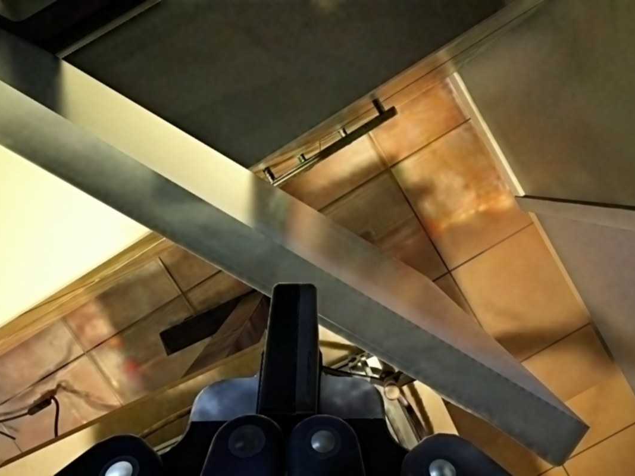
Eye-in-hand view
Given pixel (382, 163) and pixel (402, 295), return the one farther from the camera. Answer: pixel (382, 163)
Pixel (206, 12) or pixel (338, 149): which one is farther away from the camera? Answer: pixel (338, 149)
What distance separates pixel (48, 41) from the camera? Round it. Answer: about 44 centimetres
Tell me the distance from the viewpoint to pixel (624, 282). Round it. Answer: about 112 centimetres
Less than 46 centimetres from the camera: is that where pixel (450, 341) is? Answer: yes
